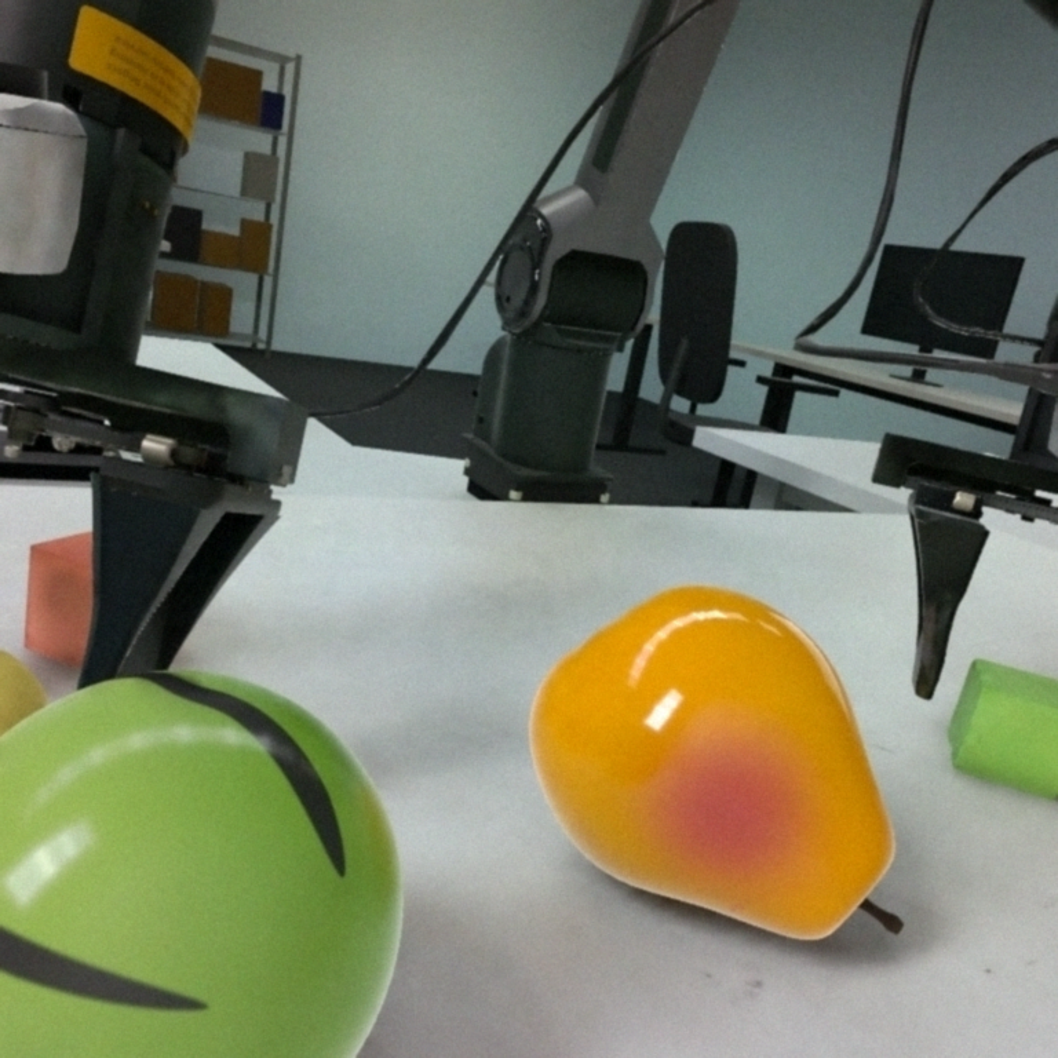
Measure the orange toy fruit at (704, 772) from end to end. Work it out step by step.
Real size ≈ 7.8 cm
Opposite edges: (647, 600), (756, 925)
Size in the image = sqrt((756 - 647)^2 + (925 - 600)^2) = 343 px
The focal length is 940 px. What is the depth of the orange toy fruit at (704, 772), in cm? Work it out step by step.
Depth = focal length * real size / size in the image = 940 * 7.8 / 343 = 21.4 cm
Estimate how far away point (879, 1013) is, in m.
0.215
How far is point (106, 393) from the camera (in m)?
0.200
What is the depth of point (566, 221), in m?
0.569
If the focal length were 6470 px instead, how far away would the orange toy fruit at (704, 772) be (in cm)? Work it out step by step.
Depth = focal length * real size / size in the image = 6470 * 7.8 / 343 = 147.1 cm
